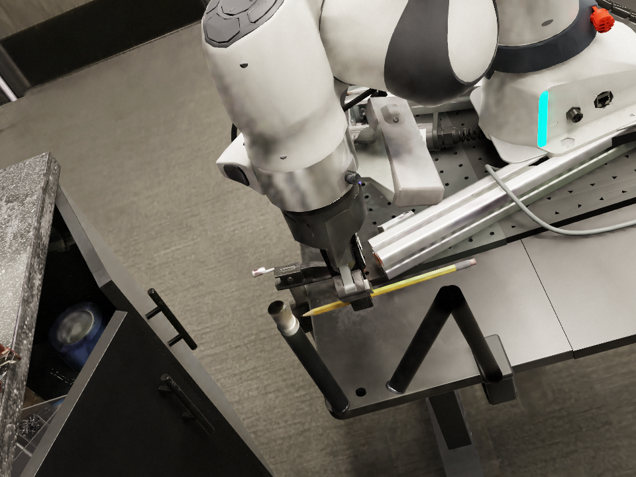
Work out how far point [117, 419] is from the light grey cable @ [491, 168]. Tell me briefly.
Somewhere around 0.56m.
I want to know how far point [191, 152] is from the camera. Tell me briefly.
Estimated at 2.51m.
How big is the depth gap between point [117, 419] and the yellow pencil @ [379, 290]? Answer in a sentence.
Point [117, 419] is 0.15m farther back.
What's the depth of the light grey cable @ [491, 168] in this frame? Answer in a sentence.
I'd estimate 0.88m.
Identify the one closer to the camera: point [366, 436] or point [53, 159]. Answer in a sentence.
Point [53, 159] is in front.
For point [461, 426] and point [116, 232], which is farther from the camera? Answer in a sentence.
Point [116, 232] is farther.
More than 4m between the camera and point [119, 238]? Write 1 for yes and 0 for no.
0
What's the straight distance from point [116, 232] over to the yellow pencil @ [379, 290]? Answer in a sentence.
I'd say 1.76m.
